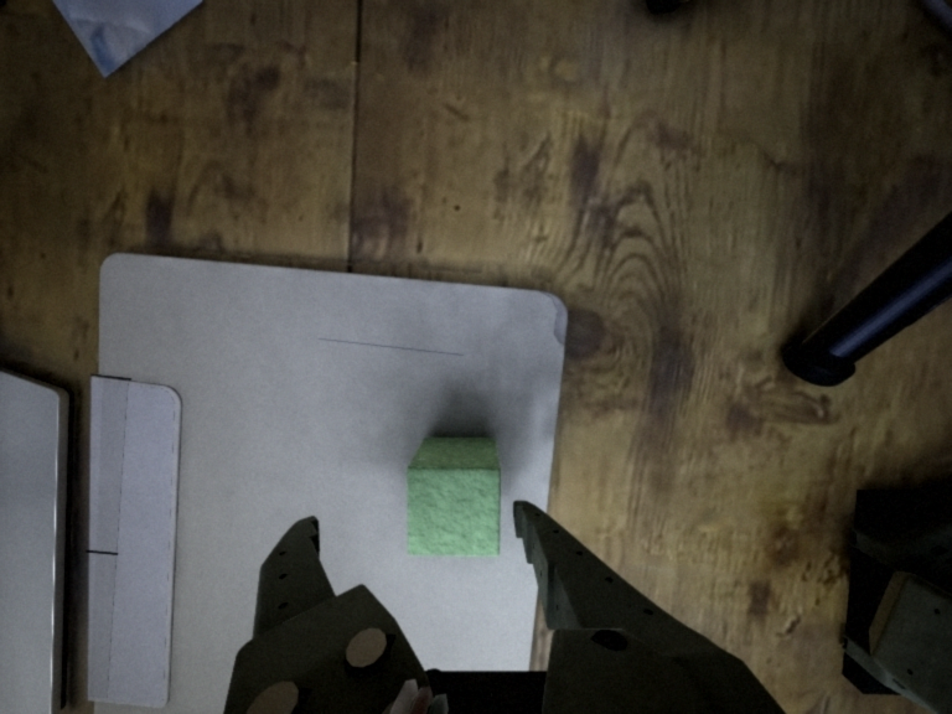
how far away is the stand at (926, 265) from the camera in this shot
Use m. 0.100 meters
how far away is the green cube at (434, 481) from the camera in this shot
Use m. 0.108 meters
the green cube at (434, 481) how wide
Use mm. 34 millimeters
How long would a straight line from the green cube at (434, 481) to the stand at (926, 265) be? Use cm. 18.1 centimeters
